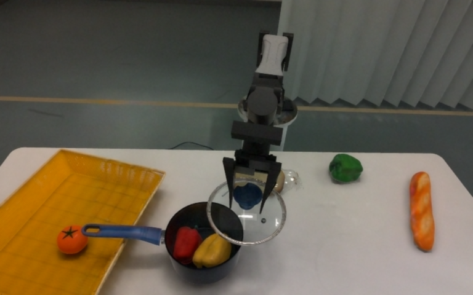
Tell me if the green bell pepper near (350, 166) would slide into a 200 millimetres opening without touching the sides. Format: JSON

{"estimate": true}

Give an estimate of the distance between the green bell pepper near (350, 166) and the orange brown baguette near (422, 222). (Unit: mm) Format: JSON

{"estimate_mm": 229}

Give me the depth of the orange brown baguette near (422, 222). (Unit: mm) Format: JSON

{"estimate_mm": 811}

